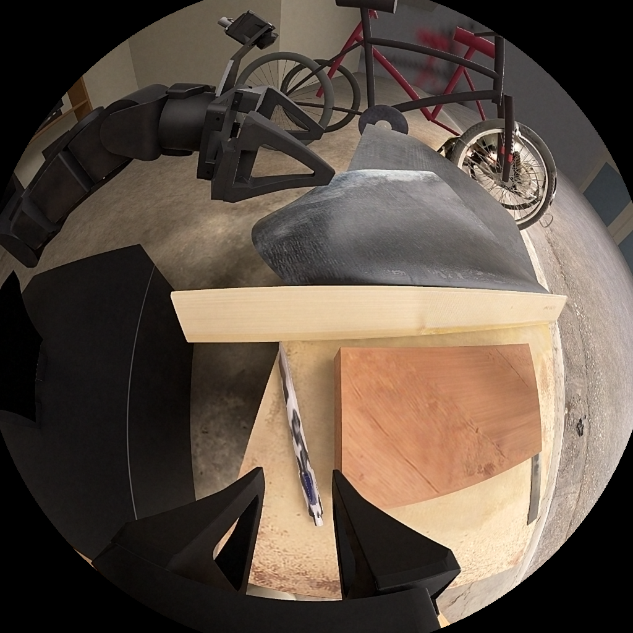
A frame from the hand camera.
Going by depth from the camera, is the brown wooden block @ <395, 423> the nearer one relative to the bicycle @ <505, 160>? yep
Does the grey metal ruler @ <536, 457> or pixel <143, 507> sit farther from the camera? pixel <143, 507>
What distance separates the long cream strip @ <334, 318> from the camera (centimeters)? 16.6 cm
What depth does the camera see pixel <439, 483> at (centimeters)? 10.9 cm
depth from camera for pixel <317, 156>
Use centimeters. 13.5 cm
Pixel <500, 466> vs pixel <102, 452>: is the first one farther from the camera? nope
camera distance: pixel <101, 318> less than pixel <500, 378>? nope
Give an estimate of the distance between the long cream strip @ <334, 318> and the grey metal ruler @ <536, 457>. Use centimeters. 27.3 cm
